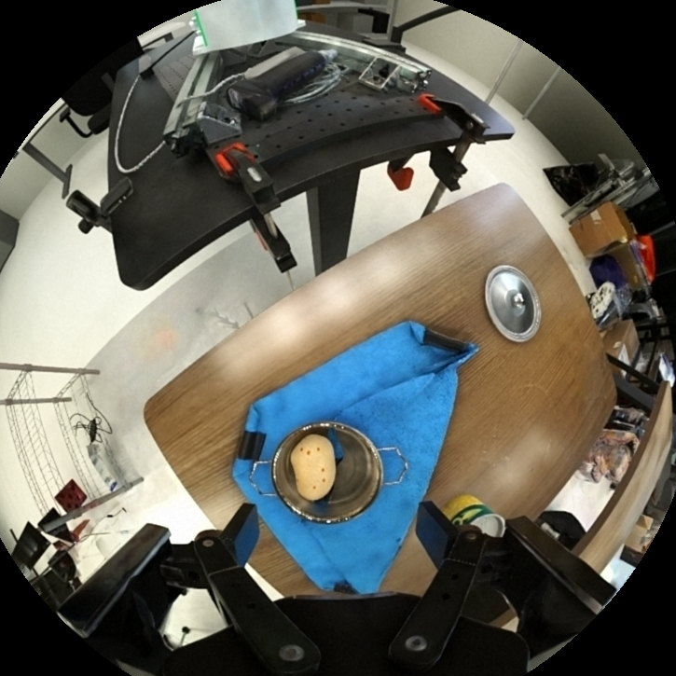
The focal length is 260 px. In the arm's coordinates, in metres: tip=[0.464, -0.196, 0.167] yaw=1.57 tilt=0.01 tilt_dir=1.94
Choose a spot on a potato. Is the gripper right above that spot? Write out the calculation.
Potato: pixel (316, 467)
Going straight down, the gripper lands at: (333, 459)
Offset right in the picture ≈ -0.015 m
Offset up in the picture ≈ -0.003 m
Picture right, in the arm's axes = (cos(yaw), sin(yaw)) = (cos(1.57), sin(1.57)) = (0.001, 1.000)
Picture up, in the arm's axes = (-sin(yaw), cos(yaw)) = (-1.000, 0.001)
Move = offset right × picture right + offset up × picture up = -0.015 × (0.001, 1.000) + (-0.003) × (-1.000, 0.001) = (0.003, -0.015) m
Target = tip + move = (0.464, -0.196) + (0.003, -0.015) = (0.467, -0.211) m
Length of the move = √(0.003² + (-0.015)²) = 0.015 m
Lined up (within 0.02 m)? 0.015 < 0.02, so yes
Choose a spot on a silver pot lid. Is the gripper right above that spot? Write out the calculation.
Silver pot lid: pixel (508, 298)
Going straight down, the gripper lands at: (333, 459)
Offset right in the picture ≈ 0.217 m
Offset up in the picture ≈ 0.165 m
Picture right, in the arm's axes = (cos(yaw), sin(yaw)) = (cos(1.57), sin(1.57)) = (0.001, 1.000)
Picture up, in the arm's axes = (-sin(yaw), cos(yaw)) = (-1.000, 0.001)
Move = offset right × picture right + offset up × picture up = 0.217 × (0.001, 1.000) + 0.165 × (-1.000, 0.001) = (-0.165, 0.217) m
Target = tip + move = (0.464, -0.196) + (-0.165, 0.217) = (0.299, 0.021) m
Length of the move = √((-0.165)² + 0.217²) = 0.273 m
Lined up (within 0.02 m)? 0.273 ≥ 0.02, so no
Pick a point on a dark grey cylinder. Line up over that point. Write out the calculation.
Dark grey cylinder: pixel (261, 103)
Going straight down, the gripper lands at: (333, 459)
Offset right in the picture ≈ -0.072 m
Offset up in the picture ≈ 0.346 m
Picture right, in the arm's axes = (cos(yaw), sin(yaw)) = (cos(1.57), sin(1.57)) = (0.001, 1.000)
Picture up, in the arm's axes = (-sin(yaw), cos(yaw)) = (-1.000, 0.001)
Move = offset right × picture right + offset up × picture up = -0.072 × (0.001, 1.000) + 0.346 × (-1.000, 0.001) = (-0.346, -0.072) m
Target = tip + move = (0.464, -0.196) + (-0.346, -0.072) = (0.118, -0.268) m
Length of the move = √((-0.346)² + (-0.072)²) = 0.353 m
Lined up already (within 0.02 m)? 0.353 ≥ 0.02, so no
